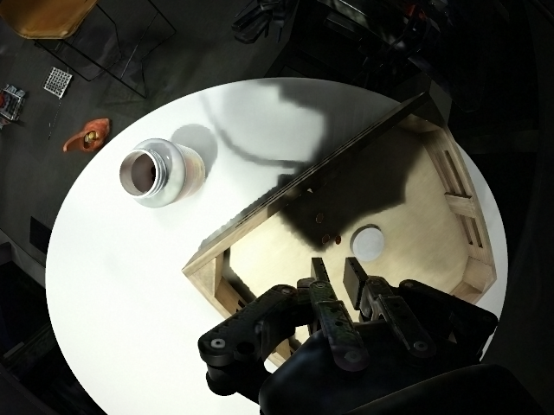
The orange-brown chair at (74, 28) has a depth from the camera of 43.2cm.
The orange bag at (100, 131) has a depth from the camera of 109.5cm.
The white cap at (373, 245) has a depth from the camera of 24.8cm.
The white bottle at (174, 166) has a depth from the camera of 16.3cm.
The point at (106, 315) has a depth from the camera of 25.9cm.
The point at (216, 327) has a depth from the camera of 8.3cm.
